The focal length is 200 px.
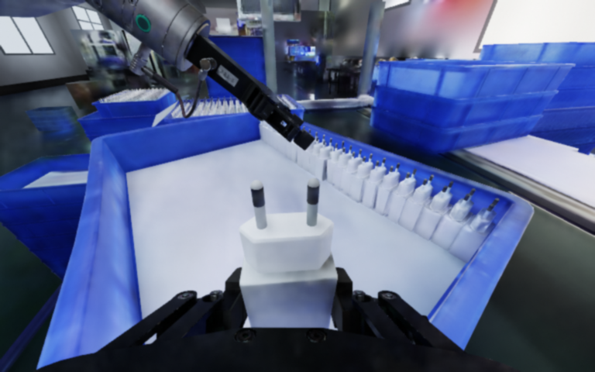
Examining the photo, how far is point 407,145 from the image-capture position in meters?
0.637

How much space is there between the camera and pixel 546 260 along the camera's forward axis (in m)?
0.283

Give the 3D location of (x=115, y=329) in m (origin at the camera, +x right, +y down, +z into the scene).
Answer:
(-0.140, 0.110, 0.157)

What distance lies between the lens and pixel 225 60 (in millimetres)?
202

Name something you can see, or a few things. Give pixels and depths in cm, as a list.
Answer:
- packed white plug [414,201]: 28.8 cm
- white board [572,177]: 44.8 cm
- stacked blue tray [441,115]: 51.4 cm

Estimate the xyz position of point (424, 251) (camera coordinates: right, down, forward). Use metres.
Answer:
(0.172, 0.089, 0.279)

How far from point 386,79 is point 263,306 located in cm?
75.2

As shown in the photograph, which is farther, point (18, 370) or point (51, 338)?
point (18, 370)

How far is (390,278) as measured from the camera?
24.5cm

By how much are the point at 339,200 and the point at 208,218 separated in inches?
8.95

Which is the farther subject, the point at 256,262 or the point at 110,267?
the point at 110,267

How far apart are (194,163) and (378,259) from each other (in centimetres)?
45.5

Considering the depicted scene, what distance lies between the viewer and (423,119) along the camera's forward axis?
1.844 ft

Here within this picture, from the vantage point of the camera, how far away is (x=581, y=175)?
1.498ft

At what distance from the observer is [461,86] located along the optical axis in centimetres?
46.6

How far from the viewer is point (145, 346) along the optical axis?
0.043 meters

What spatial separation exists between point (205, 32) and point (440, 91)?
0.541 metres

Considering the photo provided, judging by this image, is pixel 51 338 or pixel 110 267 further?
pixel 110 267
